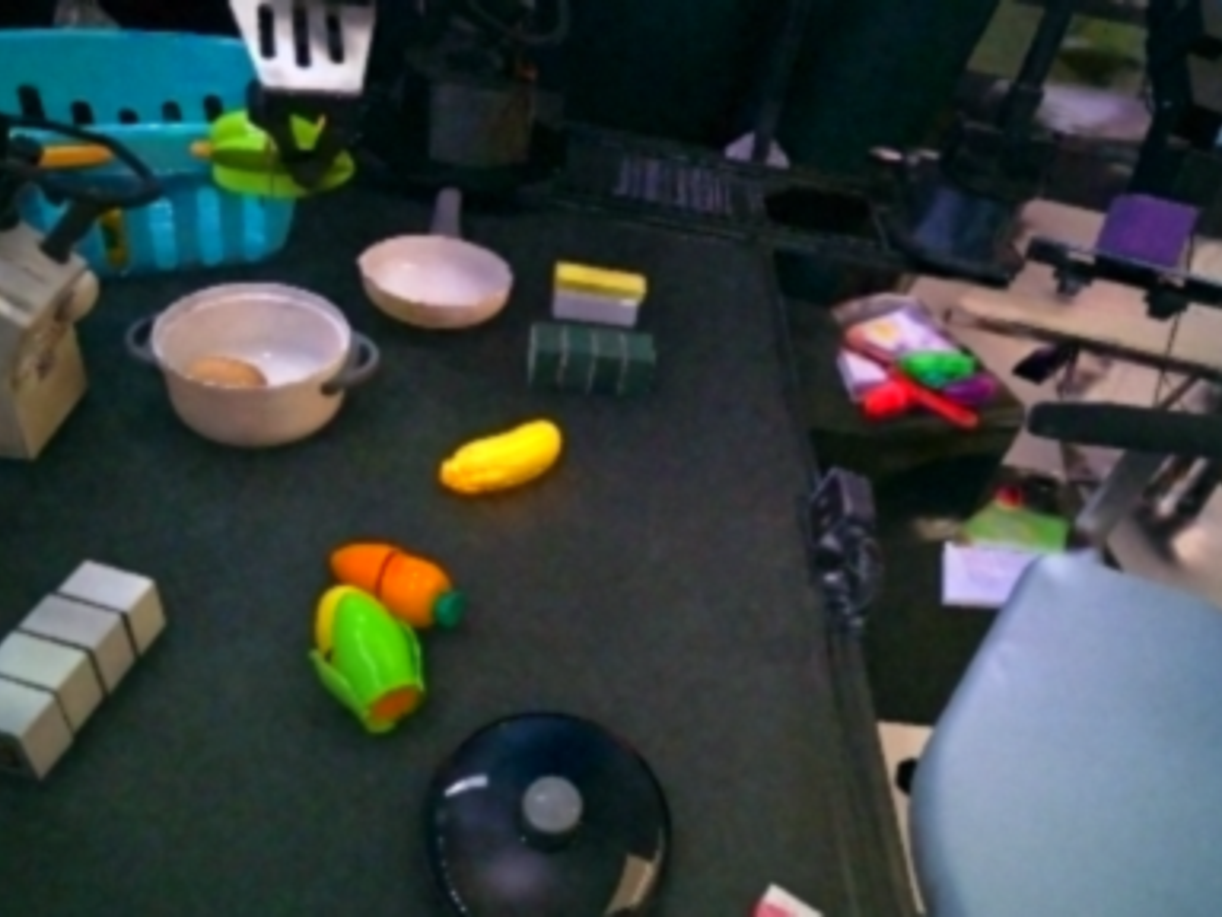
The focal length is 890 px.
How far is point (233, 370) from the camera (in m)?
0.549
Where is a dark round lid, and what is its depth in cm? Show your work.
Pixel: (523, 816)
Opposite edges: (420, 815), (670, 815)
Span in the image = 670 - 420 = 250 px
Physical span ≈ 11.7 cm
Distance = focal length × physical span / span in the image = 890 × 11.7 / 250 = 41.7 cm
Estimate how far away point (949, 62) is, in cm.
106.0
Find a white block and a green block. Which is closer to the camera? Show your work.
White block: at (109, 670), depth ≈ 42.2 cm
Green block: at (571, 374), depth ≈ 66.2 cm
Comparison: 42.2 < 66.2
Closer to the camera: white block
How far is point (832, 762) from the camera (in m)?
0.475
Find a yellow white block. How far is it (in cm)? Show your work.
Pixel: (615, 284)
Opposite edges: (553, 274), (645, 289)
Span in the image = √((645 - 553)² + (289 - 274)²) = 93 px
Physical span ≈ 7.7 cm
Distance = focal length × physical span / span in the image = 890 × 7.7 / 93 = 73.7 cm
